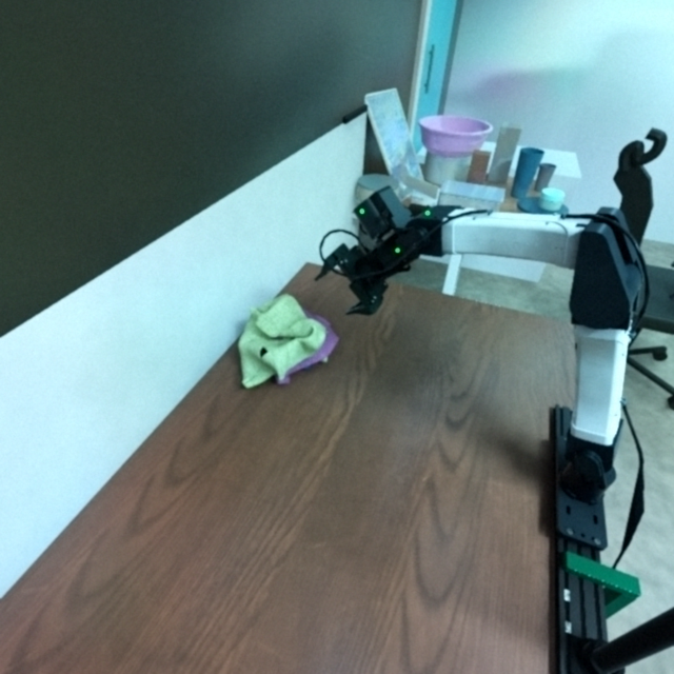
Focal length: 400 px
Need depth of the blue cup at pixel x=526, y=178 from the camera.
Options: 172.3 centimeters | 302.9 centimeters
172.3 centimeters
the camera and the small round container at pixel x=549, y=202 less than 300 centimeters apart?
Options: No | Yes
Yes
How far away does point x=529, y=491 sit from the point where this was shot?
Options: 107.7 centimeters | 72.2 centimeters
72.2 centimeters
The purple basin at pixel x=456, y=131 is it farther from camera than the pale blue rectangular box at pixel x=457, y=189?
Options: No | Yes
Yes
If I'm looking through this camera, how far away is the tall grey box at pixel x=501, y=156?
Options: 186.5 centimeters | 109.3 centimeters | 318.0 centimeters | 64.1 centimeters
186.5 centimeters
Let me know the depth of the brown carton at pixel x=479, y=156.
Options: 167.3 centimeters | 45.3 centimeters | 87.1 centimeters
167.3 centimeters
Distance of the light green cloth at pixel x=295, y=342 from the lens?
Options: 380.8 centimeters | 40.5 centimeters | 85.5 centimeters | 180.4 centimeters
85.5 centimeters
Which one is less deep in the scene, point x=177, y=142 or point x=567, y=324?
Options: point x=177, y=142 | point x=567, y=324
point x=177, y=142
